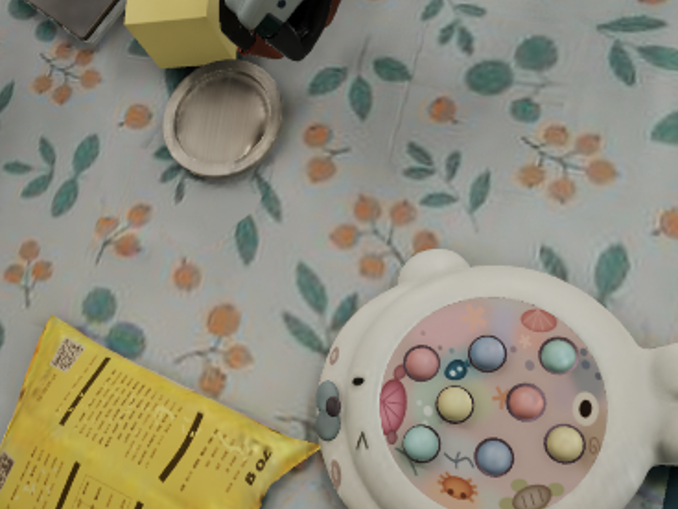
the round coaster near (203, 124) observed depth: 66.0 centimeters.
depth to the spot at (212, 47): 65.3 centimeters.
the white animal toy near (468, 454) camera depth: 50.1 centimeters.
